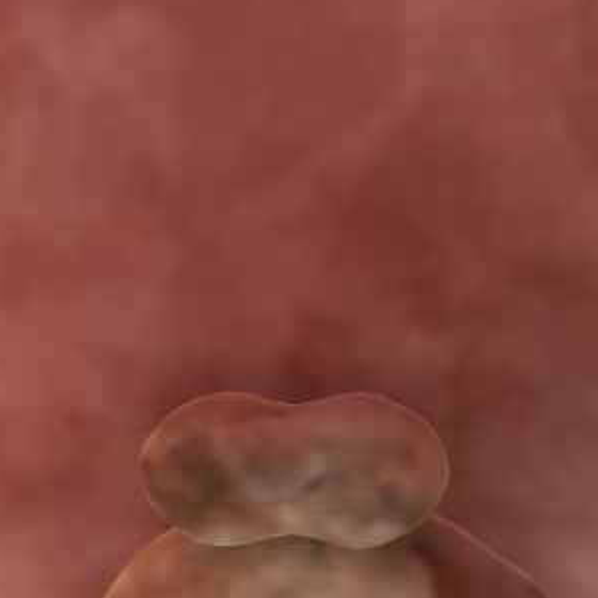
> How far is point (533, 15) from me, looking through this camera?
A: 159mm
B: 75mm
A
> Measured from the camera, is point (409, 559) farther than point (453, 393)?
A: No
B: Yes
A
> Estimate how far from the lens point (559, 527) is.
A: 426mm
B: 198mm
B
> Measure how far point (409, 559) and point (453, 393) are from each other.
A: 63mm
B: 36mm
B
